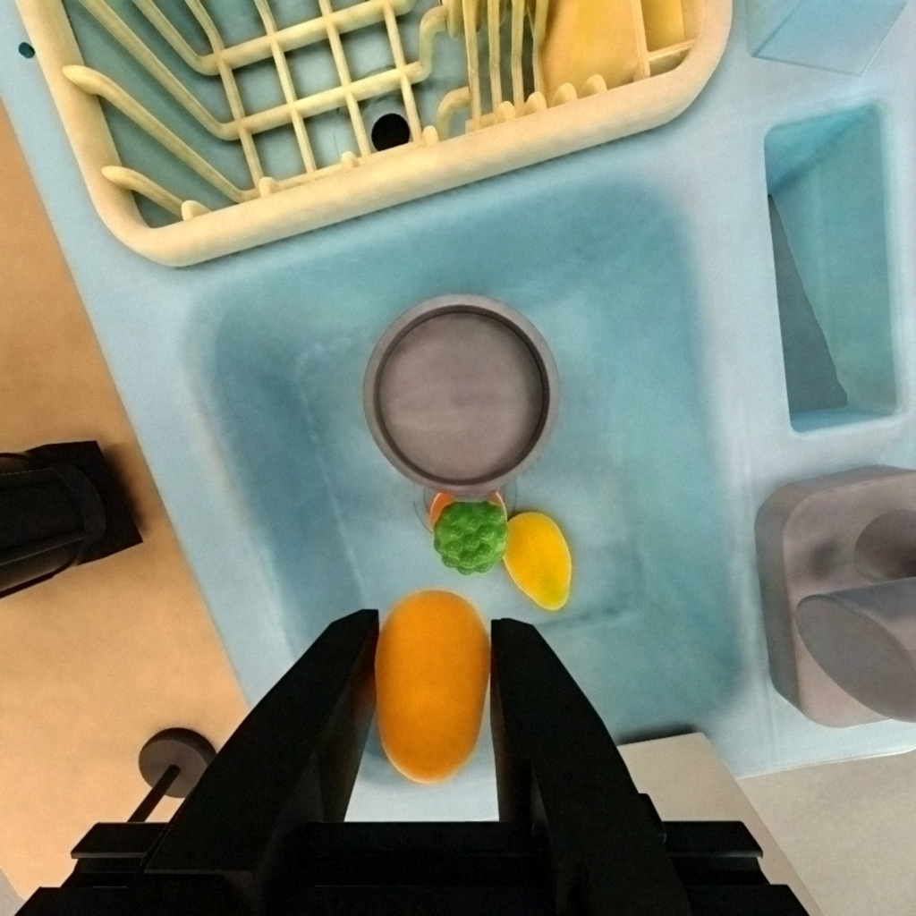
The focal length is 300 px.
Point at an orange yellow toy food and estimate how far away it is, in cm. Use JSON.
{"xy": [444, 692], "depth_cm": 6.0}
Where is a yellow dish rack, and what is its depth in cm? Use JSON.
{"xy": [653, 49], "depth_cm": 9.3}
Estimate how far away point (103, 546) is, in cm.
21.7
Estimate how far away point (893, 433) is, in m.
0.099
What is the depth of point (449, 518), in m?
0.120
